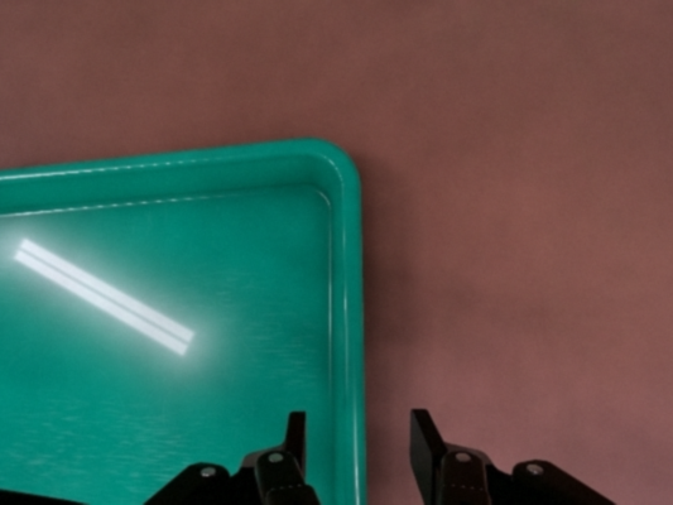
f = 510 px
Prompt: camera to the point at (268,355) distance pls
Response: Approximately 0.300m

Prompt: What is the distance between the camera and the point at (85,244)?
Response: Approximately 0.341m

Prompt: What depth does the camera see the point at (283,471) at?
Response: Approximately 0.139m

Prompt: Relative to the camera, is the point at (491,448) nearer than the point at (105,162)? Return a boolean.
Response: True

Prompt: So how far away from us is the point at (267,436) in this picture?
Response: Approximately 0.292m

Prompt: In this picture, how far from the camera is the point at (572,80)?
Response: Approximately 0.290m

